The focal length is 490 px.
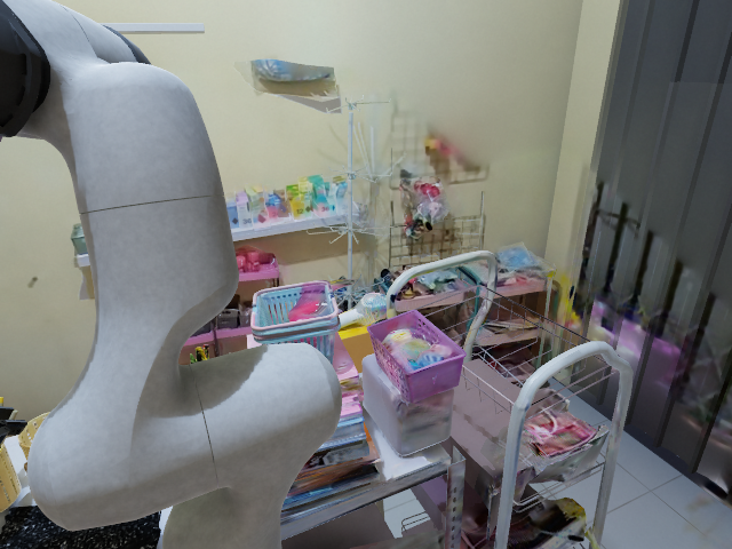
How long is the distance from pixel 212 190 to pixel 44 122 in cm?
12.3

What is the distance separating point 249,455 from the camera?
1.301 ft

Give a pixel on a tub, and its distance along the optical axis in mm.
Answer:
(431, 413), 834 mm

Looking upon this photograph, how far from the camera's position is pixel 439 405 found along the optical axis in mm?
835

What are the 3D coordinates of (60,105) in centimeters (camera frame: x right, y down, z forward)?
(-21.6, -11.9, 34.5)

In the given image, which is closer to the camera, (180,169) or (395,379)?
(180,169)

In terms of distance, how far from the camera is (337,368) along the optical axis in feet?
2.51

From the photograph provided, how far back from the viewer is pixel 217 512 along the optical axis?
0.45 metres

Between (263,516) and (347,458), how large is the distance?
1.083 feet

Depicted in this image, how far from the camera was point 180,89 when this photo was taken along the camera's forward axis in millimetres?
369

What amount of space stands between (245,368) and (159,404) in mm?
74

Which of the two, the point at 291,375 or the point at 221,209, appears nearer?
the point at 221,209

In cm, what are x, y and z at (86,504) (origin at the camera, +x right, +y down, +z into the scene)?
(-20.1, 16.6, 35.1)

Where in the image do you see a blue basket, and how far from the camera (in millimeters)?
[304,329], 706 millimeters

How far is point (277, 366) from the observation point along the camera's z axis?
1.382 ft

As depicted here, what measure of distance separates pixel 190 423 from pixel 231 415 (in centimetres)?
3.1

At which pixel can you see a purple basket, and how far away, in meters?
(451, 378), 0.798 meters

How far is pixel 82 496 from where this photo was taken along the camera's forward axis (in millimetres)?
349

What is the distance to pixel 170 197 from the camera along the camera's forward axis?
353 millimetres

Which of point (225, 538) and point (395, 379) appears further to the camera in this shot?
point (395, 379)
